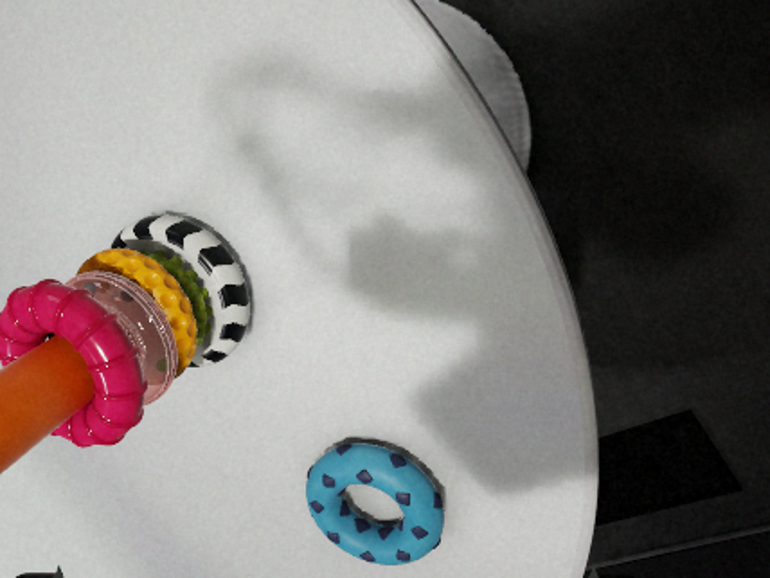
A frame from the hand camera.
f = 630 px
Could you tell me the width of the blue ring at column 378, row 467?
0.094 meters
Depth reading at the stacking toy post at column 35, row 409?
0.291 meters
Based on this photo, what's the distance between the blue ring at column 378, row 467 and the pink ring at column 121, row 375?
0.174 meters
